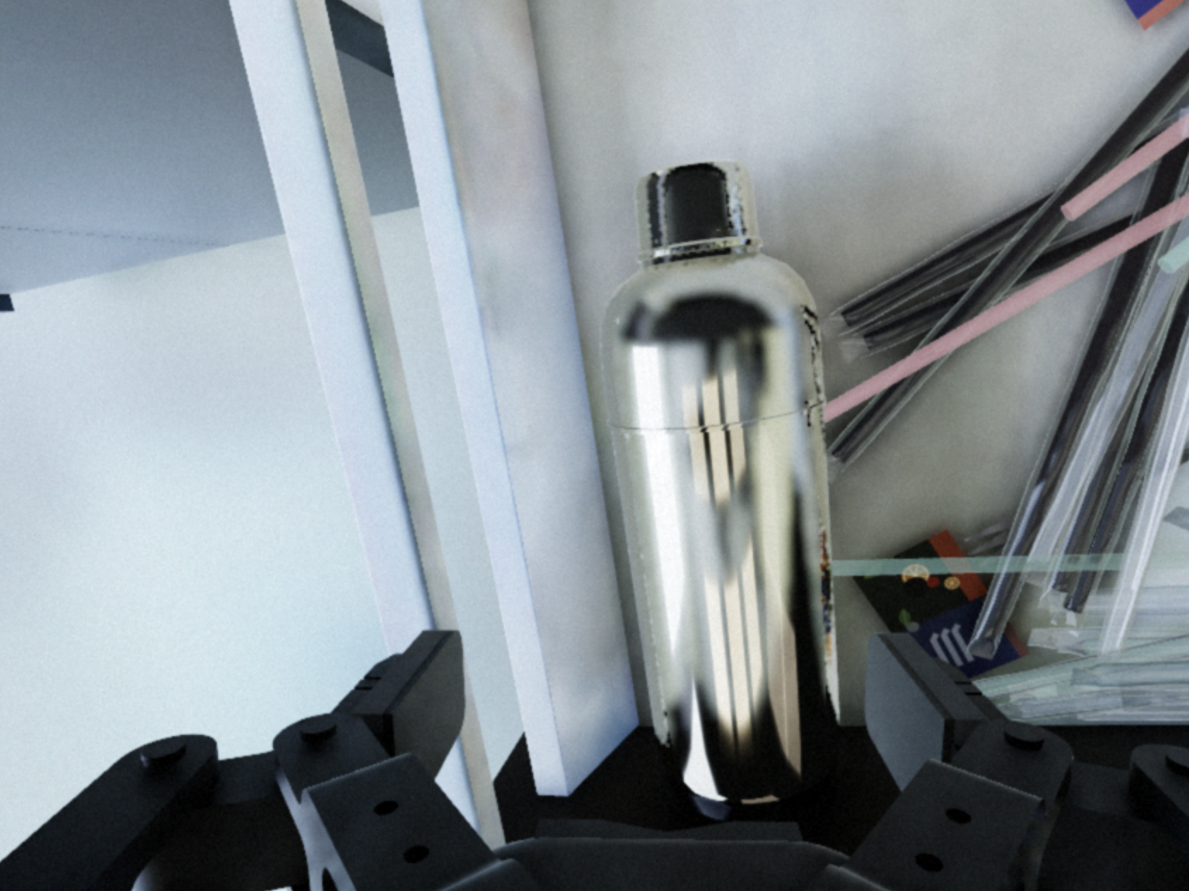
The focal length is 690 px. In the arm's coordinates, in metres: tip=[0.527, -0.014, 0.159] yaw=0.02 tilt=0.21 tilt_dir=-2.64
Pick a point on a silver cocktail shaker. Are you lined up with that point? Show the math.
Silver cocktail shaker: pixel (743, 372)
Going straight down, the gripper lands at: (702, 549)
Gap right in the picture ~ 0.011 m
Gap up in the picture ~ 0.055 m
Picture right, in the arm's axes = (cos(yaw), sin(yaw)) = (cos(0.02), sin(0.02)) = (1.000, 0.020)
Picture up, in the arm's axes = (-sin(yaw), cos(yaw)) = (-0.020, 1.000)
Move = gap right * picture right + gap up * picture up = 0.011 * (1.000, 0.020) + 0.055 * (-0.020, 1.000) = (0.010, 0.055) m
Target = tip + move = (0.527, -0.014) + (0.010, 0.055) = (0.537, 0.041) m
Length of the move = sqrt(0.010**2 + 0.055**2) = 0.056 m
Lined up (within 0.02 m)? 0.056 >= 0.02, so no
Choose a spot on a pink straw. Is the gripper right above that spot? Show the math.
Pink straw: pixel (1139, 165)
Going straight down, the gripper lands at: (702, 549)
Gap right in the picture ~ 0.125 m
Gap up in the picture ~ 0.113 m
Picture right, in the arm's axes = (cos(yaw), sin(yaw)) = (cos(0.02), sin(0.02)) = (1.000, 0.020)
Picture up, in the arm's axes = (-sin(yaw), cos(yaw)) = (-0.020, 1.000)
Move = gap right * picture right + gap up * picture up = 0.125 * (1.000, 0.020) + 0.113 * (-0.020, 1.000) = (0.123, 0.116) m
Target = tip + move = (0.527, -0.014) + (0.123, 0.116) = (0.650, 0.102) m
Length of the move = sqrt(0.123**2 + 0.116**2) = 0.169 m
Lined up (within 0.02 m)? 0.169 >= 0.02, so no
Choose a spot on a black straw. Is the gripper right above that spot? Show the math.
Black straw: pixel (1178, 66)
Going straight down, the gripper lands at: (702, 549)
Gap right in the picture ~ 0.134 m
Gap up in the picture ~ 0.140 m
Picture right, in the arm's axes = (cos(yaw), sin(yaw)) = (cos(0.02), sin(0.02)) = (1.000, 0.020)
Picture up, in the arm's axes = (-sin(yaw), cos(yaw)) = (-0.020, 1.000)
Move = gap right * picture right + gap up * picture up = 0.134 * (1.000, 0.020) + 0.140 * (-0.020, 1.000) = (0.131, 0.143) m
Target = tip + move = (0.527, -0.014) + (0.131, 0.143) = (0.658, 0.129) m
Length of the move = sqrt(0.131**2 + 0.143**2) = 0.194 m
Lined up (within 0.02 m)? 0.194 >= 0.02, so no
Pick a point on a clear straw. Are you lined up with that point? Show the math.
Clear straw: pixel (1160, 459)
Going straight down, the gripper lands at: (702, 549)
Gap right in the picture ~ 0.143 m
Gap up in the picture ~ 0.024 m
Picture right, in the arm's axes = (cos(yaw), sin(yaw)) = (cos(0.02), sin(0.02)) = (1.000, 0.020)
Picture up, in the arm's axes = (-sin(yaw), cos(yaw)) = (-0.020, 1.000)
Move = gap right * picture right + gap up * picture up = 0.143 * (1.000, 0.020) + 0.024 * (-0.020, 1.000) = (0.143, 0.027) m
Target = tip + move = (0.527, -0.014) + (0.143, 0.027) = (0.670, 0.013) m
Length of the move = sqrt(0.143**2 + 0.027**2) = 0.146 m
Lined up (within 0.02 m)? 0.146 >= 0.02, so no
